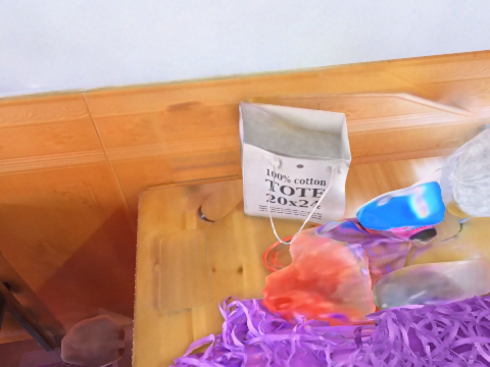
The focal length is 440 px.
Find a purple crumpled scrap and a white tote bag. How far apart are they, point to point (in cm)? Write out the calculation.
Purple crumpled scrap: at (382, 261), depth: about 87.3 cm
White tote bag: at (296, 171), depth: about 80.1 cm
Offset in the image plane: about 24.7 cm
Depth offset = 87.3 - 80.1 = 7.2 cm
Total distance = sqrt(offset in the image plane^2 + depth offset^2) = sqrt(24.7^2 + 7.2^2) = 25.7 cm
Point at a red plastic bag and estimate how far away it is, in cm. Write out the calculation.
Position in the image: (323, 264)
Edges: (267, 275), (370, 275)
Apparent size = 370 - 267 = 103 px
Physical size: about 19.3 cm
Depth = focal length * physical size / apparent size = 440 * 19.3 / 103 = 82.4 cm
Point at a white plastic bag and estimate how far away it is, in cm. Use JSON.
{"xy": [482, 173], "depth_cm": 93.8}
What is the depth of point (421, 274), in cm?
84.1
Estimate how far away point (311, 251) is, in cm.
85.1
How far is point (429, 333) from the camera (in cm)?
70.9
